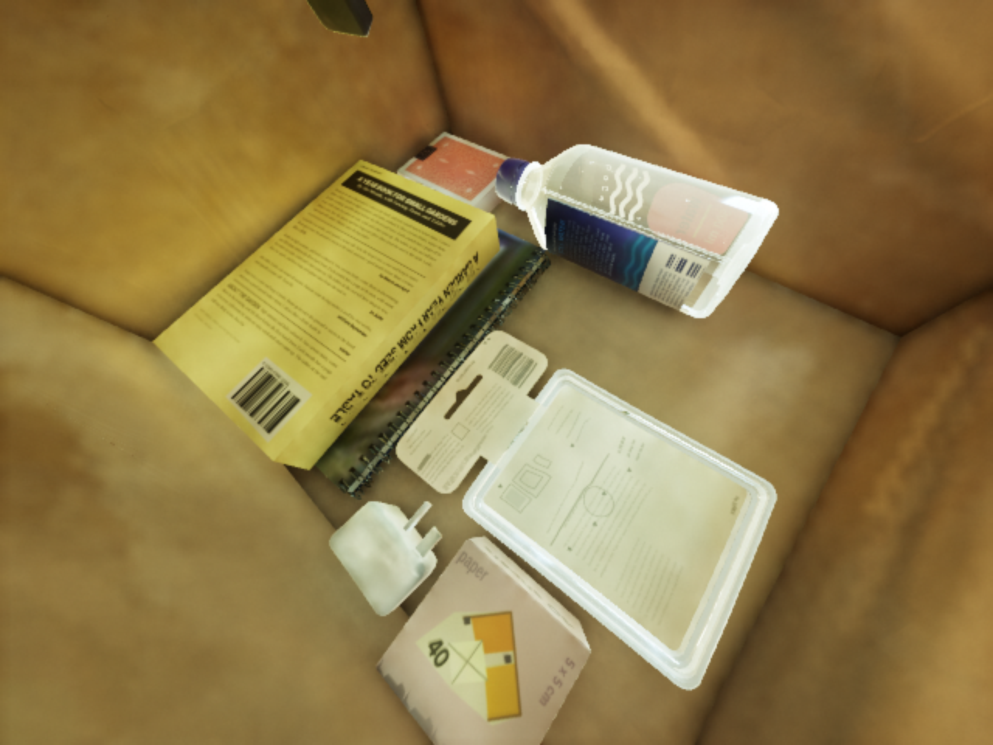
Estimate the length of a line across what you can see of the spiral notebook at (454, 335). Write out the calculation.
Physical size ≈ 21.3 cm
Edge pixels: (337, 487), (527, 242)
Size in the image = √((527 - 337)² + (487 - 242)²) = 310 px
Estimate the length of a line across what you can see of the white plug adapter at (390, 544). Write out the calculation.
Physical size ≈ 4.4 cm
Edge pixels: (360, 510), (423, 581)
Size in the image = √((423 - 360)² + (581 - 510)²) = 95 px
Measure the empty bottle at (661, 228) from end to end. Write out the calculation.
Physical size ≈ 15.7 cm
Edge pixels: (524, 170), (746, 265)
Size in the image = √((746 - 524)² + (265 - 170)²) = 241 px
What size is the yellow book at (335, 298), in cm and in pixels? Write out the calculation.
Physical size ≈ 20.1 cm
Edge pixels: (224, 412), (441, 192)
Size in the image = √((441 - 224)² + (412 - 192)²) = 309 px
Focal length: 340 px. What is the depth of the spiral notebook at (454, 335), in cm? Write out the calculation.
Depth = focal length × physical size / size in the image = 340 × 21.3 / 310 = 23.4 cm
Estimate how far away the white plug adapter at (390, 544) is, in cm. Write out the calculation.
Depth = focal length × physical size / size in the image = 340 × 4.4 / 95 = 15.7 cm
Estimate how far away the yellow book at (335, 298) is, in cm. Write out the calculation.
Depth = focal length × physical size / size in the image = 340 × 20.1 / 309 = 22.1 cm
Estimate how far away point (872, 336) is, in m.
0.206
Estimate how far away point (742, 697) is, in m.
0.138
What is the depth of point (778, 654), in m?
0.136
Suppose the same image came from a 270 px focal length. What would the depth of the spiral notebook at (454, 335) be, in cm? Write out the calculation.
Depth = focal length × physical size / size in the image = 270 × 21.3 / 310 = 18.6 cm
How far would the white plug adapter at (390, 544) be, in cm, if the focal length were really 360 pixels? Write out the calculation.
Depth = focal length × physical size / size in the image = 360 × 4.4 / 95 = 16.7 cm
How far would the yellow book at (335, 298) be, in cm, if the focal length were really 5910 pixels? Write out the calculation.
Depth = focal length × physical size / size in the image = 5910 × 20.1 / 309 = 384.4 cm
